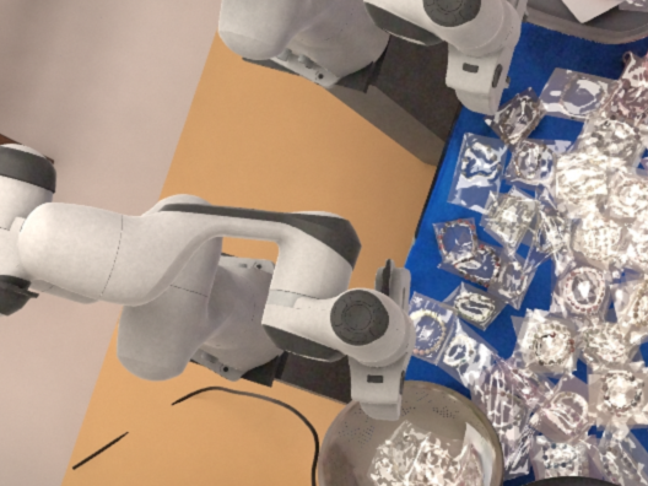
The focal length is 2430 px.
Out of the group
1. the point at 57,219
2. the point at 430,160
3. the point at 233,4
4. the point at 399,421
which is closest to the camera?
the point at 57,219

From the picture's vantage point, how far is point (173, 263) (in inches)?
117.23

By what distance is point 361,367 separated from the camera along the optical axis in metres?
3.105

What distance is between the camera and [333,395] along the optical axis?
12.575 feet

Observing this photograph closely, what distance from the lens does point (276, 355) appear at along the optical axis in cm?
358.1

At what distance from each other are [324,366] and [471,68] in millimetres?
781

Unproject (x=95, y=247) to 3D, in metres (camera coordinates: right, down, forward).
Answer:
(-0.277, 0.005, 2.942)

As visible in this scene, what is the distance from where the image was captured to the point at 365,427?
3506 millimetres

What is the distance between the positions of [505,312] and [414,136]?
0.636m

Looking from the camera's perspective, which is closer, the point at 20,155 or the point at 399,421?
the point at 20,155

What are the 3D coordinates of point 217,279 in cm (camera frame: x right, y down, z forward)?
(-14.8, 5.1, 338.8)

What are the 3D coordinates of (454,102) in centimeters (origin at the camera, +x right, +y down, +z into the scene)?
(21.6, -23.2, 399.7)

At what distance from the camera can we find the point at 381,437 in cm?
352.2

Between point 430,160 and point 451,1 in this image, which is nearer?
point 451,1

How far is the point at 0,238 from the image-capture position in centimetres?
299.1

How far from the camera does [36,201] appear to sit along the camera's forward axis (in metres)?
3.015

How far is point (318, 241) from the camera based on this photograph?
303.1cm

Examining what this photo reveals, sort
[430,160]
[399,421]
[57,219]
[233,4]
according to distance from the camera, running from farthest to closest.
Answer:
[430,160]
[399,421]
[233,4]
[57,219]

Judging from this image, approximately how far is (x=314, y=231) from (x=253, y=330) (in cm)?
48.0

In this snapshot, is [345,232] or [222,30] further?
[222,30]

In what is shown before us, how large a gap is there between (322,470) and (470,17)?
0.784 metres

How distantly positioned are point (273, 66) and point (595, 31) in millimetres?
524

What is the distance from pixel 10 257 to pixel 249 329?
56.7cm
